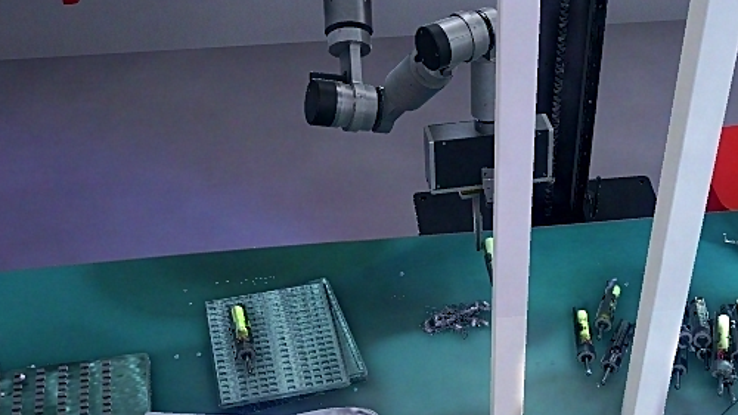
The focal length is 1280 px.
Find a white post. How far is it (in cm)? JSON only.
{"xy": [690, 112], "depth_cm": 122.6}
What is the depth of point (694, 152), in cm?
126.4
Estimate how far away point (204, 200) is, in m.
3.079
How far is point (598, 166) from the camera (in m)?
3.242
